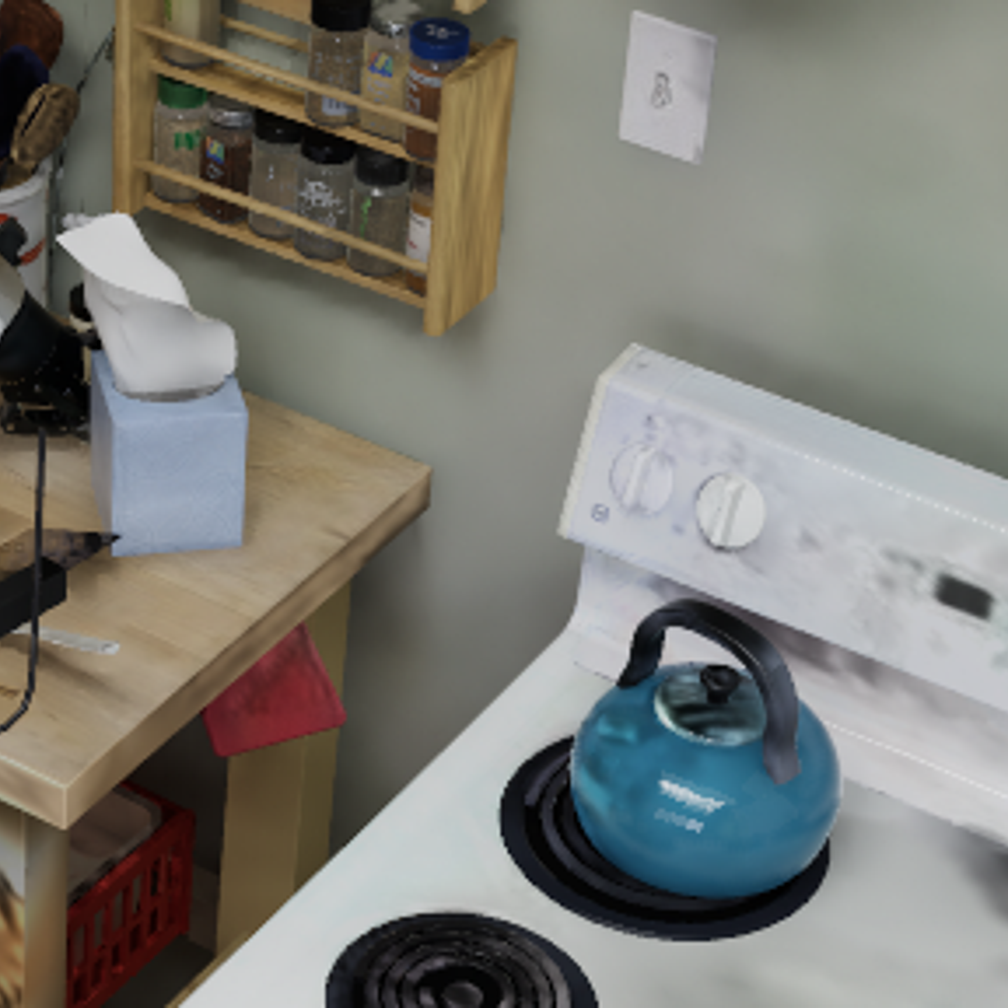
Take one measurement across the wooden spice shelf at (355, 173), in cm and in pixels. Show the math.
Physical size ≈ 33.9 cm
Opposite edges: (112, 149), (503, 189)
Apparent size = √((503 - 112)² + (189 - 149)²) = 393 px
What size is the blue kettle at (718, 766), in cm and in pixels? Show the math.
Physical size ≈ 19.2 cm
Opposite edges: (598, 697), (829, 830)
Apparent size = √((829 - 598)² + (830 - 697)²) = 267 px
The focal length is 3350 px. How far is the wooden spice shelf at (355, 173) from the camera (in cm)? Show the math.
Depth = focal length · physical size / apparent size = 3350 · 33.9 / 393 = 289.0 cm
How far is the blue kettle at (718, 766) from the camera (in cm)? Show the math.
Depth = focal length · physical size / apparent size = 3350 · 19.2 / 267 = 240.9 cm
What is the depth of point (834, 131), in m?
2.50
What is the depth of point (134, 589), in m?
2.72
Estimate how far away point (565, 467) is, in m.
2.81
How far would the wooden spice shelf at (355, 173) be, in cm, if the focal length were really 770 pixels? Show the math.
Depth = focal length · physical size / apparent size = 770 · 33.9 / 393 = 66.4 cm
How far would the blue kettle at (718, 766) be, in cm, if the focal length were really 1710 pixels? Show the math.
Depth = focal length · physical size / apparent size = 1710 · 19.2 / 267 = 123.0 cm
